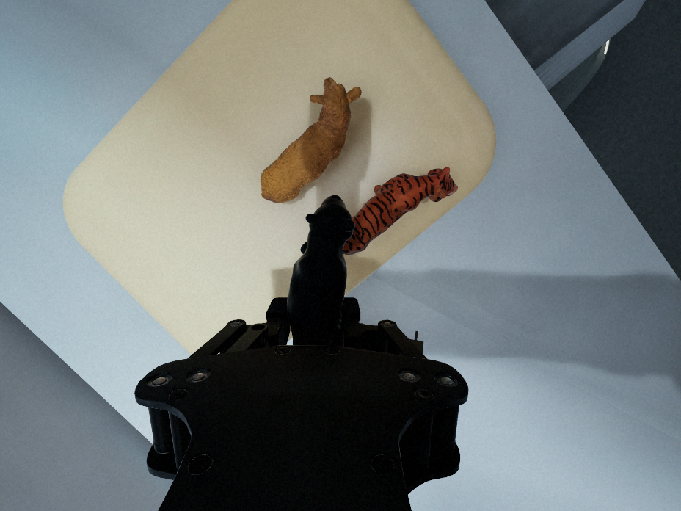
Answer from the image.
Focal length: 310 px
Prompt: Let me know whether the black animal toy near (319,296) is farther from the camera than 6 centimeters. Return JSON.
Response: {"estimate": true}

Prompt: Depth-wise, pixel (431,318) or the orange tiger toy near (385,213): which comes first? Return JSON.
Response: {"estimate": "orange tiger toy near (385,213)"}

Prompt: Camera distance of pixel (273,140)? Measure in cm. Return JSON.
Response: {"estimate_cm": 24.4}

Prompt: Estimate the camera's range to the yellow animal toy near (335,108). Measure in cm. Return JSON.
Response: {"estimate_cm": 18.2}

Prompt: Answer this for the image: pixel (614,506) closer to the camera than pixel (224,122)? Return JSON.
Response: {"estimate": false}

Prompt: is pixel (652,490) closer than 80 centimeters to the camera
Return JSON.
Response: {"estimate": true}

Prompt: What's farther from the viewpoint: pixel (337,379) or pixel (568,354)? Return JSON.
Response: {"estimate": "pixel (568,354)"}

